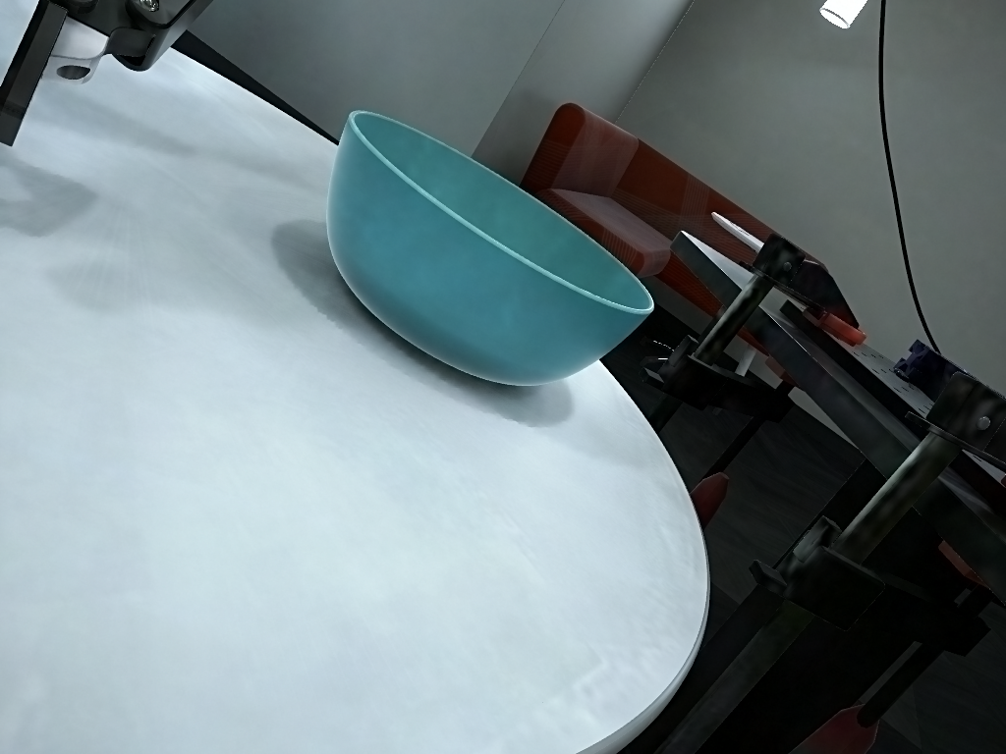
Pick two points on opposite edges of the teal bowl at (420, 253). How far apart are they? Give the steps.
Physical size ≈ 14.3 cm
Opposite edges: (330, 181), (606, 353)
Apparent size = √((606 − 330)² + (353 − 181)²) = 325 px
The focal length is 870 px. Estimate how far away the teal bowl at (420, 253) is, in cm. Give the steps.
Distance from the camera = focal length × physical size / apparent size = 870 × 14.3 / 325 = 38.3 cm
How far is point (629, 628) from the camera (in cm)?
29.0
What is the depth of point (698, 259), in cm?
67.4
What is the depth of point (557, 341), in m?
0.370
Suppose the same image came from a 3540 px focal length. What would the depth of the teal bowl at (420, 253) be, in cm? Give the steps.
Distance from the camera = focal length × physical size / apparent size = 3540 × 14.3 / 325 = 155.8 cm
